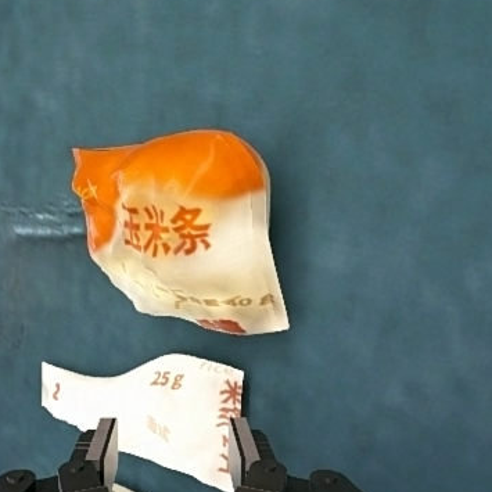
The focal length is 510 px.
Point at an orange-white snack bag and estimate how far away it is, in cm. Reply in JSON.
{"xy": [178, 212], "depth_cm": 19.5}
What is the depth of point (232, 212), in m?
0.194
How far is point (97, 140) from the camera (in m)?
0.305
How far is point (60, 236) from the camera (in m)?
0.330
